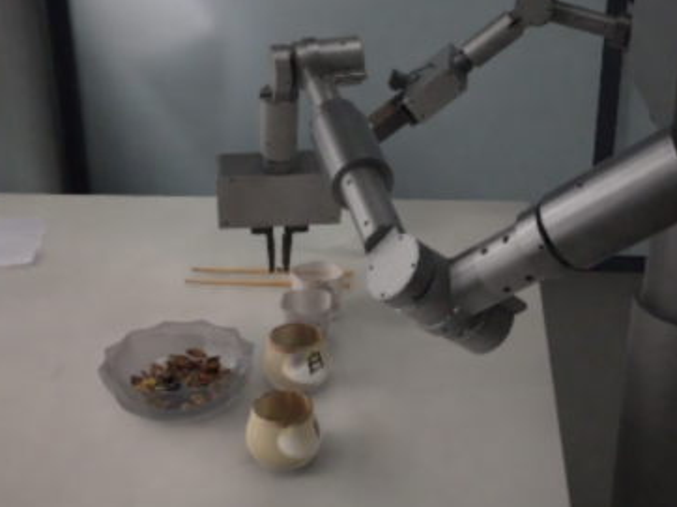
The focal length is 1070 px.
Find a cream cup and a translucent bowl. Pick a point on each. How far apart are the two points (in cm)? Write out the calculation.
Cream cup: at (285, 433), depth ≈ 110.8 cm
Translucent bowl: at (234, 354), depth ≈ 129.2 cm
Offset in the image plane ≈ 8.9 cm
Depth offset = 129.2 - 110.8 = 18.4 cm
Total distance = √(offset in the image plane² + depth offset²) = √(8.9² + 18.4²) = 20.4 cm
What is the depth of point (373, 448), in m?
1.162
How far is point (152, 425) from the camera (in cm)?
122.2
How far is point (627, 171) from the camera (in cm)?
75.7
